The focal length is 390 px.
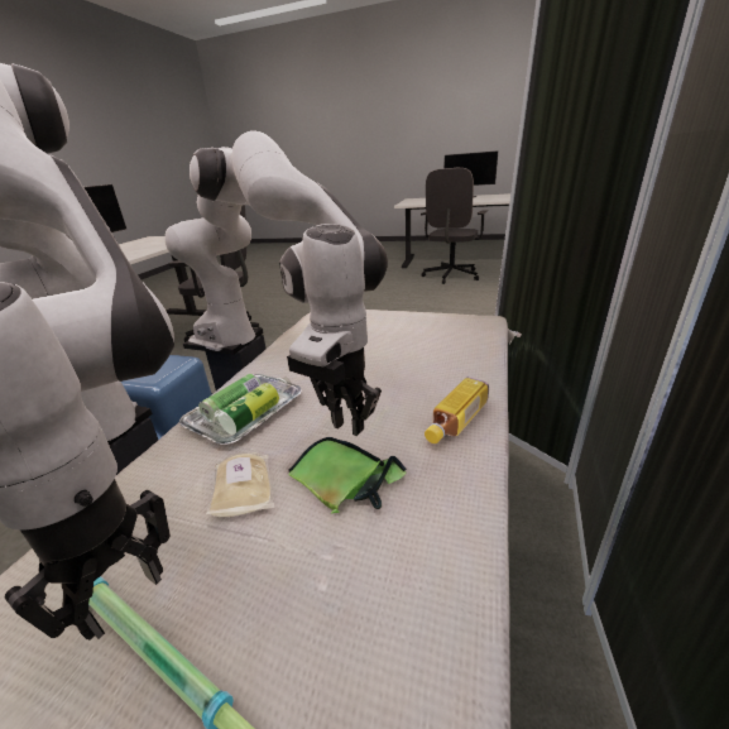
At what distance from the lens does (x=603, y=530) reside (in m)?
1.13

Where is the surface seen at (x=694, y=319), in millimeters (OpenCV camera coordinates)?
(605, -85, 735)

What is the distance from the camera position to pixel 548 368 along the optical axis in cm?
153.8

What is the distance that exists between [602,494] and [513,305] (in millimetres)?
745

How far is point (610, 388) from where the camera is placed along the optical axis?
4.013ft

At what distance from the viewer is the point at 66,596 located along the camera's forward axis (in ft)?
1.19

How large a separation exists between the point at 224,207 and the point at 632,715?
1.54 meters

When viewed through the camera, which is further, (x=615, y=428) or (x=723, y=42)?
(x=615, y=428)

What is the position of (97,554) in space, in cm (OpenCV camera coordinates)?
(-25.5, 18.0, 36.1)

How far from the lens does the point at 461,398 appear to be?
0.81 m

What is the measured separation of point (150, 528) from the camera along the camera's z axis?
16.86 inches

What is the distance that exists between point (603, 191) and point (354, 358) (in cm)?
107.0

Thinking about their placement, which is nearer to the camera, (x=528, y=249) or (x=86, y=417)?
(x=86, y=417)

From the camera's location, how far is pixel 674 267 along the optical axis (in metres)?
0.86

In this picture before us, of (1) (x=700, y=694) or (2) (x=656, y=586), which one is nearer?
(1) (x=700, y=694)

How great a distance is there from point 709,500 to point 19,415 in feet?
3.12

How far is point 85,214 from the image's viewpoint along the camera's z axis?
0.38 m
